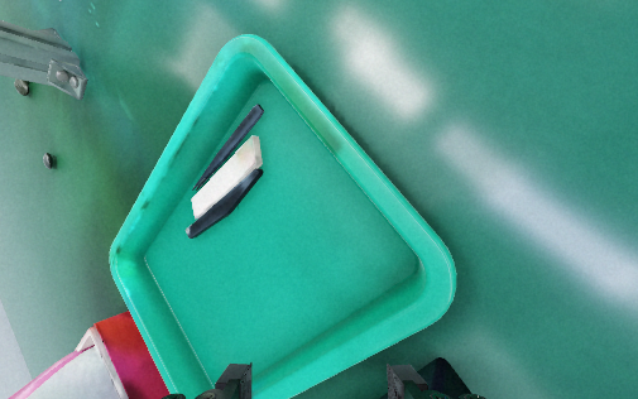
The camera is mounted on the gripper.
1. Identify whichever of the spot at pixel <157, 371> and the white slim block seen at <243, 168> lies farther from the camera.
The spot at pixel <157, 371>.
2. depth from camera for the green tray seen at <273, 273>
0.213m.
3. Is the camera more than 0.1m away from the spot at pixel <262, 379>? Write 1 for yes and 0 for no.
1
